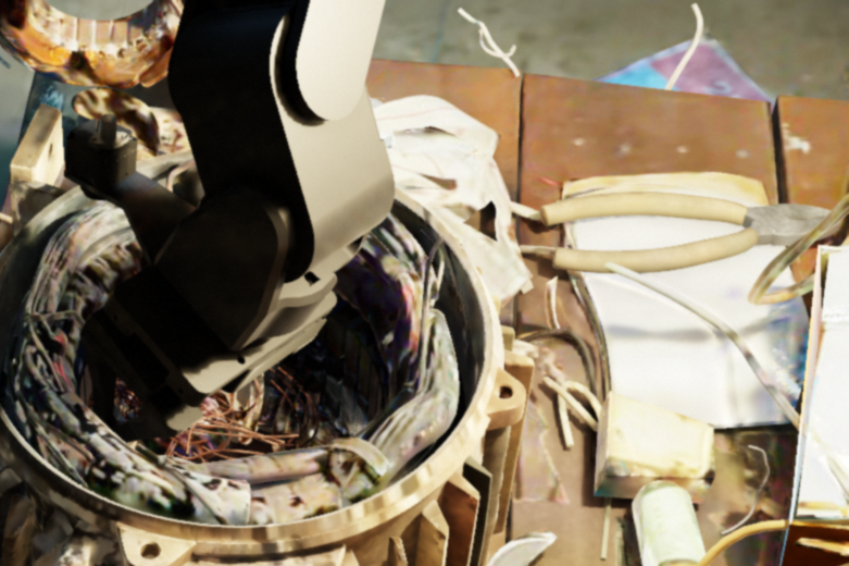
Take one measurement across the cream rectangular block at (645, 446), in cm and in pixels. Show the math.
Actual span ≈ 6.1 cm
Edges: (596, 443), (713, 451)
Span in pixels = √((713 − 596)² + (451 − 443)²) = 117 px
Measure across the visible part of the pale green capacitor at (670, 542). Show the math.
Actual span ≈ 3.1 cm
Edges: (640, 550), (700, 535)
Span in pixels = √((700 − 640)² + (550 − 535)²) = 62 px
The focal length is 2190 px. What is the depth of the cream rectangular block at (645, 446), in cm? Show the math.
Depth = focal length × actual span / span in pixels = 2190 × 6.1 / 117 = 114.2 cm
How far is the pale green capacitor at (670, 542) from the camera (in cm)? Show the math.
Depth = focal length × actual span / span in pixels = 2190 × 3.1 / 62 = 109.5 cm
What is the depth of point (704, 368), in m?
1.215
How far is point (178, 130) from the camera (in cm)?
134.7
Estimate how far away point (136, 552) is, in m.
0.947
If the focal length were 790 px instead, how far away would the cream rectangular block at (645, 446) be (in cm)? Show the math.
Depth = focal length × actual span / span in pixels = 790 × 6.1 / 117 = 41.2 cm
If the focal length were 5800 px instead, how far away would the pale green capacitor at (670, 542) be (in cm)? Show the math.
Depth = focal length × actual span / span in pixels = 5800 × 3.1 / 62 = 290.0 cm
